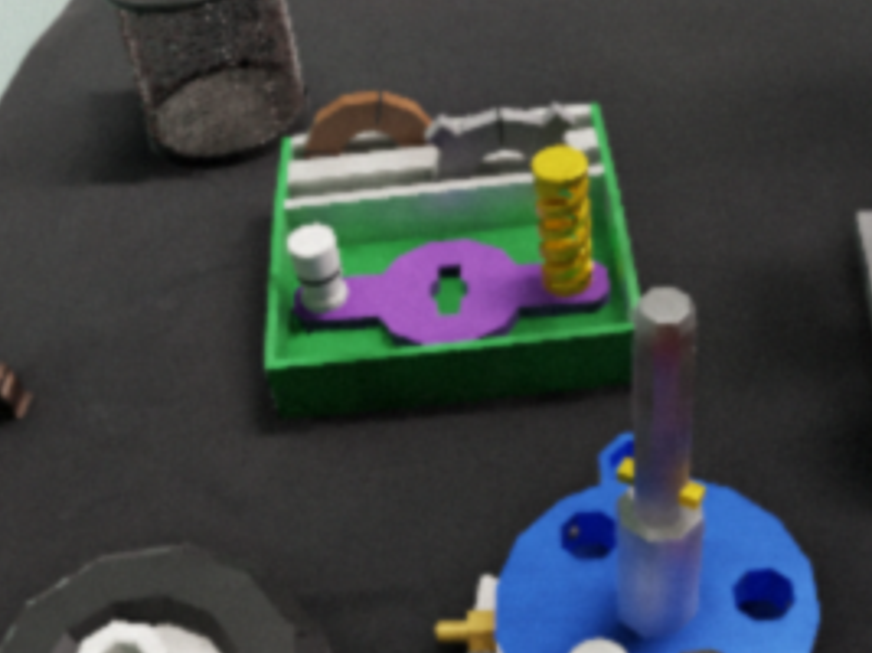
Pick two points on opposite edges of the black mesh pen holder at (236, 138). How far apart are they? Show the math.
True span ≈ 8.0 cm
Edge pixels: (131, 70), (286, 18)
Span in pixels = sqrt((286 - 131)^2 + (70 - 18)^2) = 163 px
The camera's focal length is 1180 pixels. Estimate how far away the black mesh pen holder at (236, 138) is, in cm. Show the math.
Distance from the camera = focal length * true span / span in pixels = 1180 * 8.0 / 163 = 57.9 cm
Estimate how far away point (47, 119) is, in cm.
61.8
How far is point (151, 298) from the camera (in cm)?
49.9
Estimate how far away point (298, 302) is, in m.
0.457
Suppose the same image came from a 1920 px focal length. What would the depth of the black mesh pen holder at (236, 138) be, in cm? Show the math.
Distance from the camera = focal length * true span / span in pixels = 1920 * 8.0 / 163 = 94.2 cm
